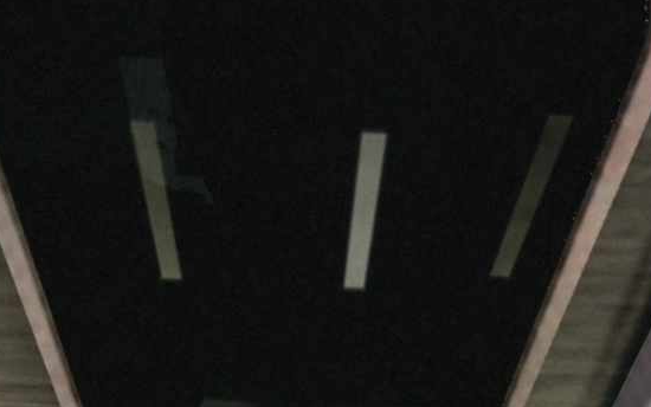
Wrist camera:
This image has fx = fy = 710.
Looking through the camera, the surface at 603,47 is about 3 inches away.
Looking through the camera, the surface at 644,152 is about 4 inches away.
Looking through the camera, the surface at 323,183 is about 3 inches away.
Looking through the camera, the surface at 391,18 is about 3 inches away.
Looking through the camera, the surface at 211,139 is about 3 inches away.
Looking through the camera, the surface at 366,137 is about 3 inches away.
